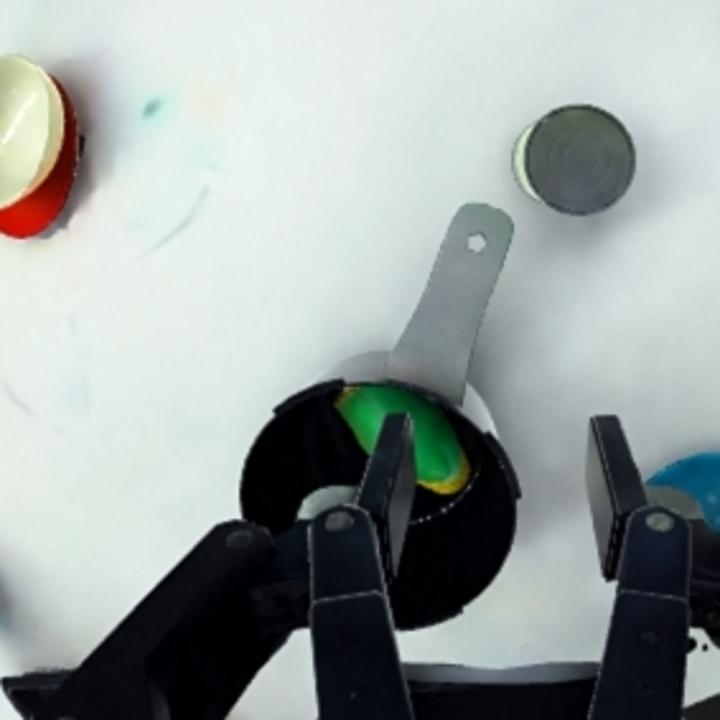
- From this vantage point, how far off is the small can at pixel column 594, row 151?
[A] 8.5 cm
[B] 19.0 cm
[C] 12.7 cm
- [B]
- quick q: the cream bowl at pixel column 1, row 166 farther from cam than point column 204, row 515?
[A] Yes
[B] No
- [B]
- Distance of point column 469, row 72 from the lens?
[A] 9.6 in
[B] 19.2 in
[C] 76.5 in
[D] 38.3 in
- [A]
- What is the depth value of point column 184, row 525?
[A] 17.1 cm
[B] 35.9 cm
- [B]
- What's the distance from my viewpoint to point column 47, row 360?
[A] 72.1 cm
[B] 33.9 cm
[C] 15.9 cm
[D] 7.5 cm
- [B]
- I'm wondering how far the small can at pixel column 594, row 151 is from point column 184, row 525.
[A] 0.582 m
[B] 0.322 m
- [B]
